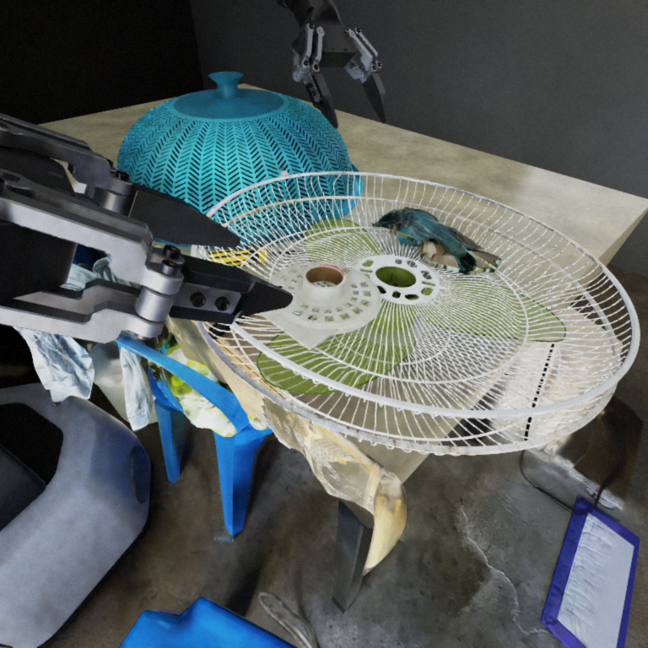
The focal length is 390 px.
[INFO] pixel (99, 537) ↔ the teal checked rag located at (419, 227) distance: 88.7 centimeters
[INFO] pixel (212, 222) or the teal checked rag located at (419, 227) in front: pixel (212, 222)
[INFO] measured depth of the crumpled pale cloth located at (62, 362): 58.6 centimeters
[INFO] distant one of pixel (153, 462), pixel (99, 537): pixel (153, 462)
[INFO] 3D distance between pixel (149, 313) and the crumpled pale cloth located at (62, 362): 58.2 centimeters
